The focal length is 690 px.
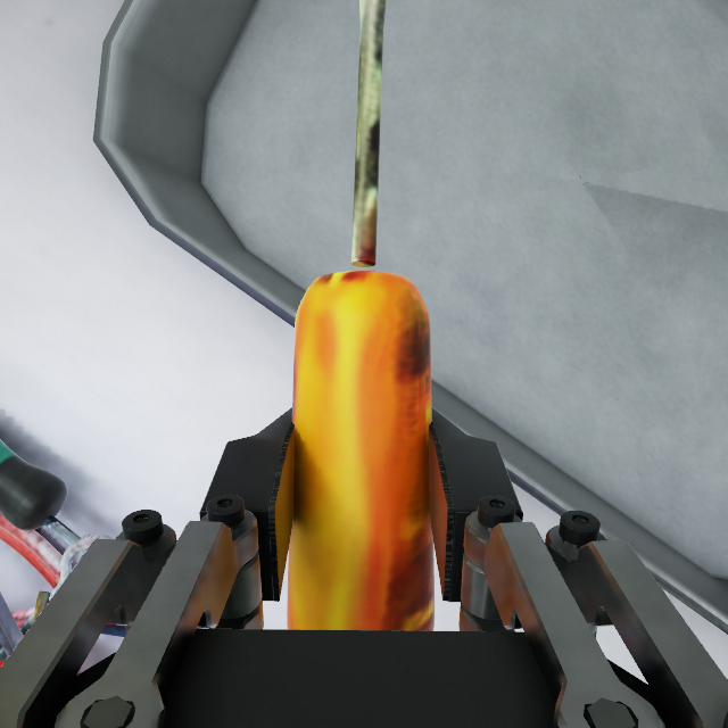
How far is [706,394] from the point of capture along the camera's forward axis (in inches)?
11.10

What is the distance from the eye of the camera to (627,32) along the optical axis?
28.8cm

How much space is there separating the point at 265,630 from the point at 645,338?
234mm

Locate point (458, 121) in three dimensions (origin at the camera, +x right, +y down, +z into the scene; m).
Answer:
(0.039, -0.100, 0.283)

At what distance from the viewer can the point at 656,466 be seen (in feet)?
0.916

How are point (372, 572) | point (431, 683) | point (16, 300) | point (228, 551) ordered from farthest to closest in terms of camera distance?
point (16, 300)
point (372, 572)
point (228, 551)
point (431, 683)

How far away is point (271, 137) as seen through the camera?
27.9cm

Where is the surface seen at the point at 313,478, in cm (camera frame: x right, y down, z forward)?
(-1.1, 2.5, 14.9)

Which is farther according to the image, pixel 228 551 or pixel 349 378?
pixel 349 378

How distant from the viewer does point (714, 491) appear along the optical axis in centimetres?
28.0

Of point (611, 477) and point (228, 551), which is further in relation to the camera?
point (611, 477)

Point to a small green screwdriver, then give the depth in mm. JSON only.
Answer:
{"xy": [25, 488], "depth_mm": 236}

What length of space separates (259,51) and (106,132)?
85mm

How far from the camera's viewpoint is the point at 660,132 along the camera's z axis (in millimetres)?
287

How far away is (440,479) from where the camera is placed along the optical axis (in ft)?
0.435

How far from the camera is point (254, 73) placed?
0.280m

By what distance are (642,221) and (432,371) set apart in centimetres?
10.7

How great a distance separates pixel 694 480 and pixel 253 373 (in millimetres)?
184
